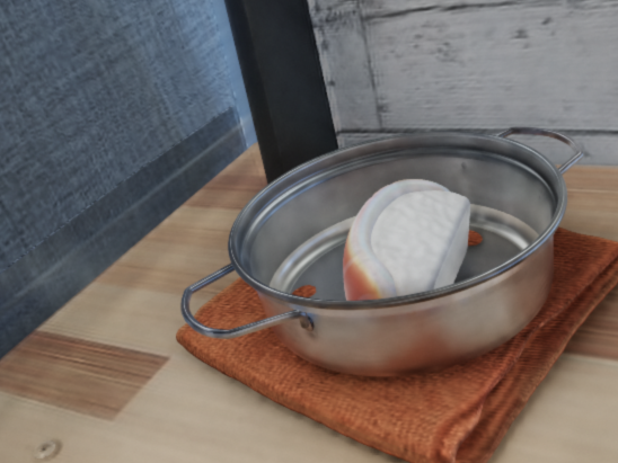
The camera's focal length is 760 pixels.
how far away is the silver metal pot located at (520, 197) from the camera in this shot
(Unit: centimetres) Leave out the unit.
24.2

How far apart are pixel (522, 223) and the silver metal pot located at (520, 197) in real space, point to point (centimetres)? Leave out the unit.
0.9

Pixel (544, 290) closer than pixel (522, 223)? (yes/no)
yes

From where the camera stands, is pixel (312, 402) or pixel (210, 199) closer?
pixel (312, 402)

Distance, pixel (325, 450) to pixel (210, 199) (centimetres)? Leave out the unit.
17.0

